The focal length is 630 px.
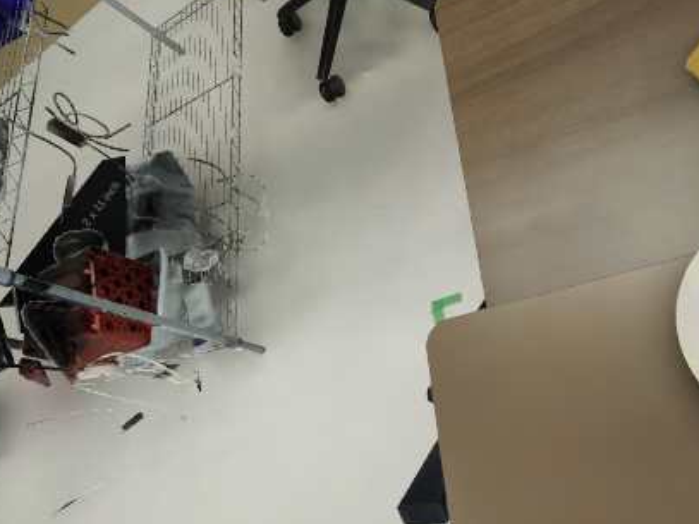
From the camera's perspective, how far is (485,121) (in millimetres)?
602

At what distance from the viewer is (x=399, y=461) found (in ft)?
4.351

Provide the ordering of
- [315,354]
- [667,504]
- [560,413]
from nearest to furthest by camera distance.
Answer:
[667,504] < [560,413] < [315,354]

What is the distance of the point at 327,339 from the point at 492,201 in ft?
3.302

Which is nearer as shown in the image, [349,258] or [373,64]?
[349,258]

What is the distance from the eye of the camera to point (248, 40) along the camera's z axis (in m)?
2.087

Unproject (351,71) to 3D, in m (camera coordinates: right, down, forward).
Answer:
(0.000, -0.524, 1.761)

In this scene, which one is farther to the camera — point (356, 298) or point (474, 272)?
point (356, 298)

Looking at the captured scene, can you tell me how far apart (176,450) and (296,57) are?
1207 millimetres

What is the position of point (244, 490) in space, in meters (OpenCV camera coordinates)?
(-0.264, 0.571, 1.536)

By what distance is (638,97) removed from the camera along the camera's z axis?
0.527 metres

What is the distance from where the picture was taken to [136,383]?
190.1cm

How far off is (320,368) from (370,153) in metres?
0.561

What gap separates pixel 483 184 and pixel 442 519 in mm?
309

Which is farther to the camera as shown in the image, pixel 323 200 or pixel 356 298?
pixel 323 200

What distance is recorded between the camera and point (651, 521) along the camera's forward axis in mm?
320

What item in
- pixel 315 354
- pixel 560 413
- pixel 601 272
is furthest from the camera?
pixel 315 354

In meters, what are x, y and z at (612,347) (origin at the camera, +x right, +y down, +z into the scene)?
(0.143, 0.047, 0.355)

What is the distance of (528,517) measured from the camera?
352mm

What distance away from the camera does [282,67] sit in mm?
1940

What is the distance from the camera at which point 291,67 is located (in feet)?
6.286

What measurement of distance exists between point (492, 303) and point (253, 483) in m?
1.169

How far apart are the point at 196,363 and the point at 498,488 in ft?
4.959
